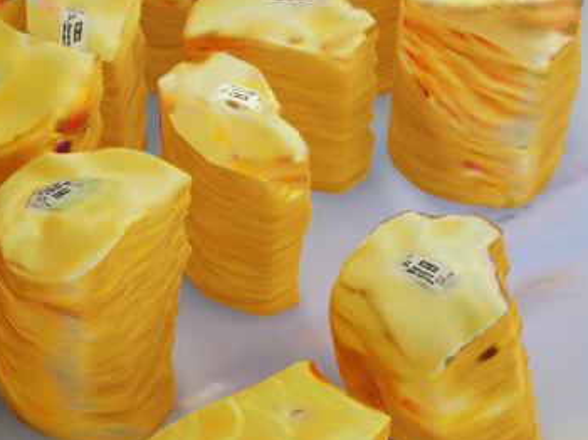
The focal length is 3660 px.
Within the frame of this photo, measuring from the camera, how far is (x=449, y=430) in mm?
3437

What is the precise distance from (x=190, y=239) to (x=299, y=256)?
4.51 inches

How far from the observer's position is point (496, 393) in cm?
344.9

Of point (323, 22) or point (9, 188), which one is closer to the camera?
point (9, 188)

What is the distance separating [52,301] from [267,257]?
0.306m

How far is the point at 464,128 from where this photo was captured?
12.451 ft

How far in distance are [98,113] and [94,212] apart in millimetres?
265

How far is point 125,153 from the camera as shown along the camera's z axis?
357.5 centimetres

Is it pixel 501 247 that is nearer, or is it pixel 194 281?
pixel 501 247

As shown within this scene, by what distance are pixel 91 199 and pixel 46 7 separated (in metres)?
0.377

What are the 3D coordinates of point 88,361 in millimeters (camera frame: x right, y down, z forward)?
(-196, 135, 3486)

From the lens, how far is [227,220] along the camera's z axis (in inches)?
144.30

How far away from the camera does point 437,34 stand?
3.793m

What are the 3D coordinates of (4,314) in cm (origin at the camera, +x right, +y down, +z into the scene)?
(-27.7, 9.1, 350.2)

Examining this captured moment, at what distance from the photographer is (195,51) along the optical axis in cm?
380.1

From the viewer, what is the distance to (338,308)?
349.5 cm

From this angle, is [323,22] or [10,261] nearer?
[10,261]

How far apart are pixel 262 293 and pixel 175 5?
1.254 feet

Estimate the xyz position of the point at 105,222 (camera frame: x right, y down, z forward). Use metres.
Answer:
(-0.179, 0.002, 3.476)

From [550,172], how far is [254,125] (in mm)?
422

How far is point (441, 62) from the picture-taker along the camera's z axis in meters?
3.797
